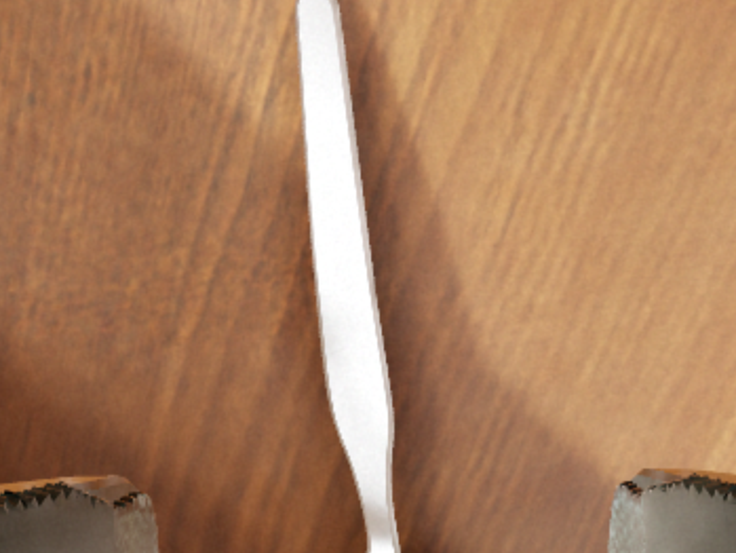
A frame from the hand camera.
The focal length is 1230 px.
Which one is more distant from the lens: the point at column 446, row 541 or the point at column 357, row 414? The point at column 446, row 541 is the more distant one.
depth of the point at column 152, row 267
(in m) 0.196 m from the camera.
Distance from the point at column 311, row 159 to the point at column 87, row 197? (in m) Looks like 0.035 m.
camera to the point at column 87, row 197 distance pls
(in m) It's roughly 0.189 m from the lens.
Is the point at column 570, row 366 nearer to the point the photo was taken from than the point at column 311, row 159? No
